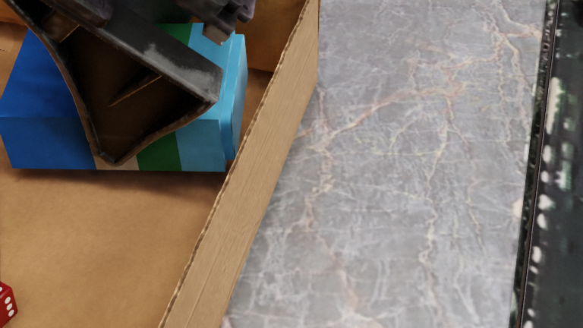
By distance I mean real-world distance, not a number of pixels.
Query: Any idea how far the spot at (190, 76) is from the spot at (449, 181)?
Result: 15.2cm
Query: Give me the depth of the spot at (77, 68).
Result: 38.1cm
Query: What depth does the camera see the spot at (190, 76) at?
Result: 36.1cm
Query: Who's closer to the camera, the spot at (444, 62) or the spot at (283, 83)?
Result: The spot at (283, 83)
